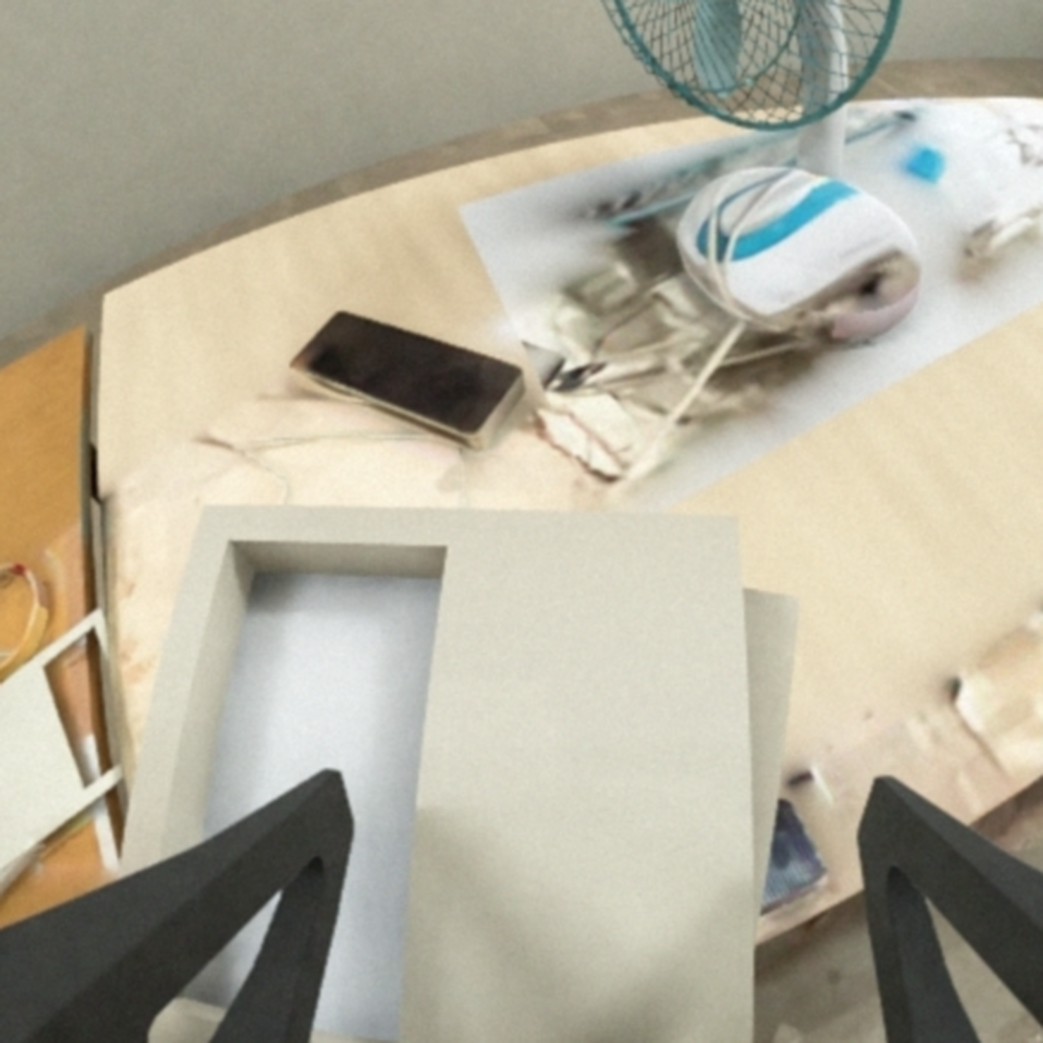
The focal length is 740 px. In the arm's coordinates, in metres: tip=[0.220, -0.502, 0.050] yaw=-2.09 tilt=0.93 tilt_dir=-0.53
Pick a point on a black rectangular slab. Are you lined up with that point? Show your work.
Black rectangular slab: pixel (446, 388)
Going straight down, the gripper lands at: (603, 822)
Offset right in the picture ~ -0.107 m
Offset up in the picture ~ 0.291 m
Picture right, in the arm's axes = (cos(yaw), sin(yaw)) = (cos(-2.09), sin(-2.09)) = (-0.496, -0.868)
Picture up, in the arm's axes = (-sin(yaw), cos(yaw)) = (0.868, -0.496)
Move = offset right * picture right + offset up * picture up = -0.107 * (-0.496, -0.868) + 0.291 * (0.868, -0.496) = (0.306, -0.051) m
New position = tip + move = (0.220, -0.502) + (0.306, -0.051) = (0.526, -0.553) m
Length of the move = sqrt(0.306**2 + (-0.051)**2) = 0.310 m
Lined up (within 0.02 m)? 0.310 >= 0.02, so no
